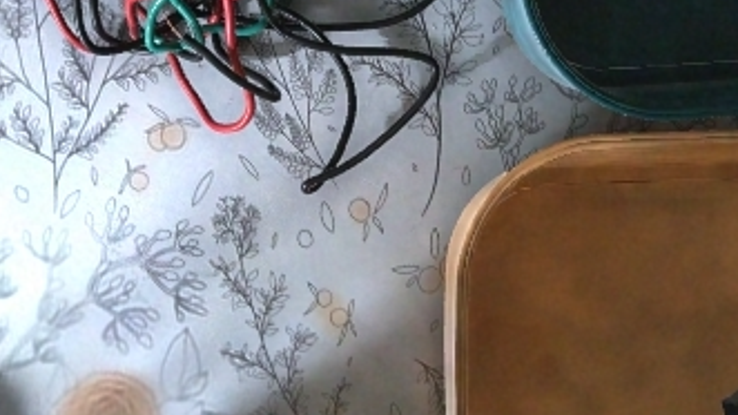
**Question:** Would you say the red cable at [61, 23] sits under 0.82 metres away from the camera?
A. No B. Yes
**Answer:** B

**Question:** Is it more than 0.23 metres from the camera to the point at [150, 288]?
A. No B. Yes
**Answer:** B

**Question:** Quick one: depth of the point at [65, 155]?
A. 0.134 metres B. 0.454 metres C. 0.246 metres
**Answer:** B

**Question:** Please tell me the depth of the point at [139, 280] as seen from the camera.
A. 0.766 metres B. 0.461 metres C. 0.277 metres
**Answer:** B

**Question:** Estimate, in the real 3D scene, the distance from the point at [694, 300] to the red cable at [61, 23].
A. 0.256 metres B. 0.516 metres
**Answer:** A

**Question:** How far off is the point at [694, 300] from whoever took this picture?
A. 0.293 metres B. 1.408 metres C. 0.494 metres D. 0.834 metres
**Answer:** C

